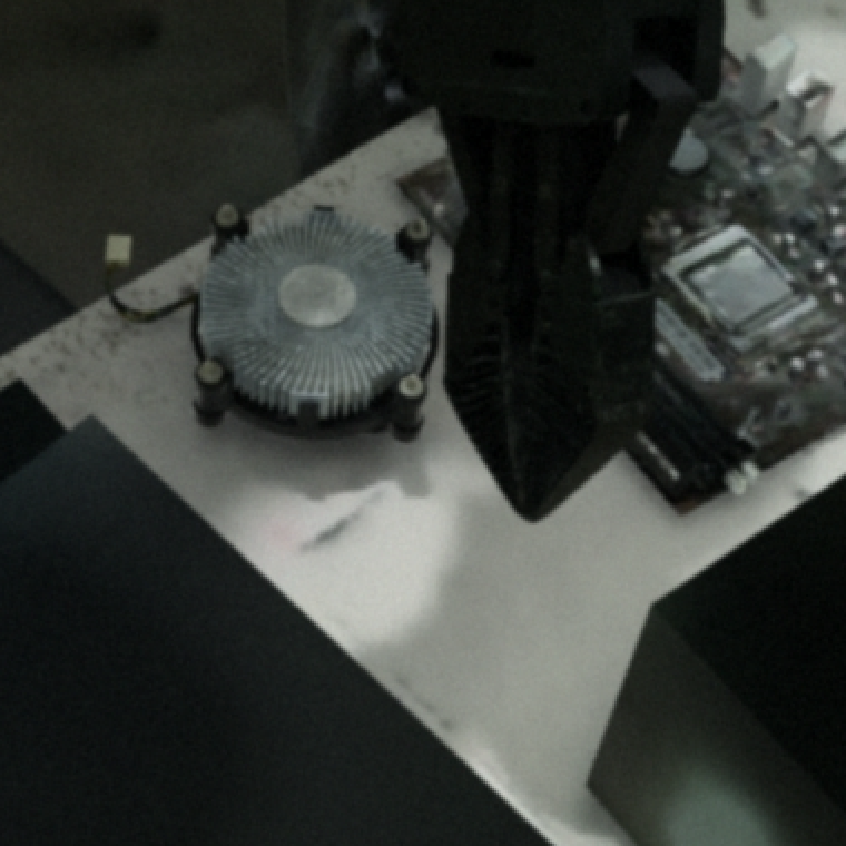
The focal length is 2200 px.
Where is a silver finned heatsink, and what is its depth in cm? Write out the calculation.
Pixel: (310, 303)
Opposite edges: (200, 315), (431, 315)
Span in the image = 431 - 200 = 231 px
Physical span ~ 8.7 cm
Depth = focal length * physical span / span in the image = 2200 * 8.7 / 231 = 82.9 cm
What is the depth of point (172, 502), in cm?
67.8
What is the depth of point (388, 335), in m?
0.818
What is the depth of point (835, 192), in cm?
91.8
